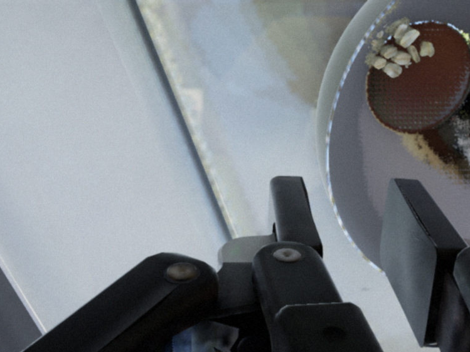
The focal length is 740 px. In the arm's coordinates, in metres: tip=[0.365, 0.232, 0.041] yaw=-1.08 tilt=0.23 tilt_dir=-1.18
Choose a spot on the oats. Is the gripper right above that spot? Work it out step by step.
Oats: at (395, 71)
Where the gripper would land: (216, 81)
Gap right in the image ≈ 0.069 m
Gap up in the image ≈ 0.002 m
Image right, in the arm's axes = (cos(yaw), sin(yaw)) = (cos(-1.08), sin(-1.08)) = (0.471, -0.882)
Image up, in the arm's axes = (-sin(yaw), cos(yaw)) = (0.882, 0.471)
Move = gap right * image right + gap up * image up = 0.069 * (0.471, -0.882) + 0.002 * (0.882, 0.471) = (0.034, -0.060) m
Target = tip + move = (0.365, 0.232) + (0.034, -0.060) = (0.399, 0.172) m
Distance to move = sqrt(0.034^2 + (-0.060)^2) = 0.069 m
Lined up (within 0.02 m)? 0.069 >= 0.02, so no
